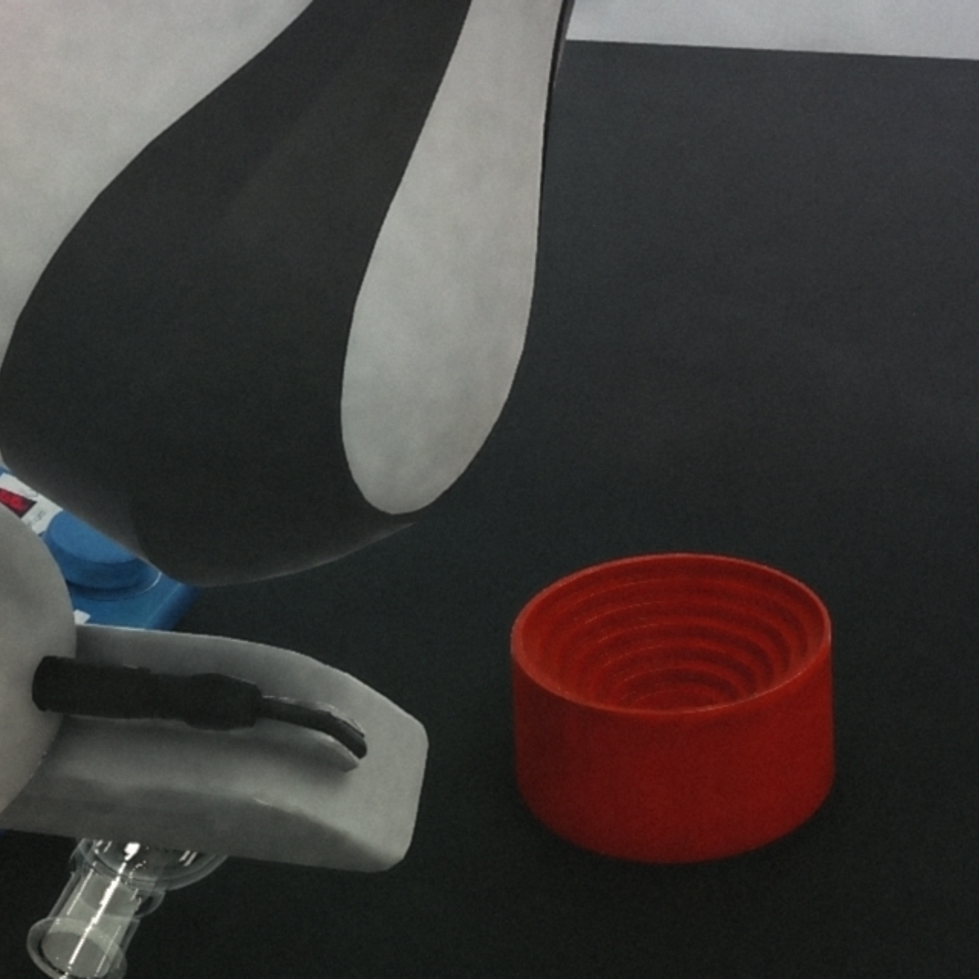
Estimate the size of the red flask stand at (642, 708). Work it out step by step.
Actual span ≈ 9.3 cm
Endpoints: (514, 713), (831, 703)
Span in pixels = √((831 − 514)² + (713 − 703)²) = 317 px
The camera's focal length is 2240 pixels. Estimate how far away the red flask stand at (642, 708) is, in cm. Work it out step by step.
Distance = focal length × actual span / span in pixels = 2240 × 9.3 / 317 = 65.7 cm
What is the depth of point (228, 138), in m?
0.339
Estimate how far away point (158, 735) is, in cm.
46.7
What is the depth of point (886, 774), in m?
0.684
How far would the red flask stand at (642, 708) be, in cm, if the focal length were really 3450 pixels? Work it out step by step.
Distance = focal length × actual span / span in pixels = 3450 × 9.3 / 317 = 101.2 cm
